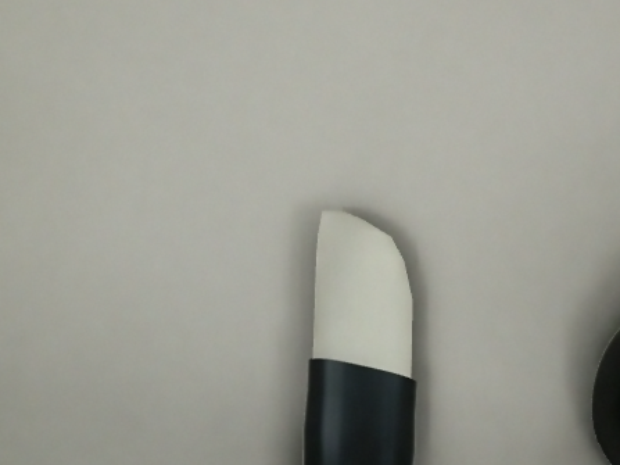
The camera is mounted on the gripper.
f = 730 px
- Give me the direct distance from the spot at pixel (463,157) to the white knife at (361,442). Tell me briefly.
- 6.7 centimetres or so.
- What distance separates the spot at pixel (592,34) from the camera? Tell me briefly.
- Maybe 16.9 centimetres.
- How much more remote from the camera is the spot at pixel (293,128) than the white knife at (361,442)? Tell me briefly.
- The spot at pixel (293,128) is farther by 2.7 centimetres.
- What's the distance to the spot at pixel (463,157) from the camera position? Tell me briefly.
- The spot at pixel (463,157) sits about 16.6 centimetres away.
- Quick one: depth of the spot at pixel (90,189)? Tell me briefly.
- The depth is 17.0 centimetres.
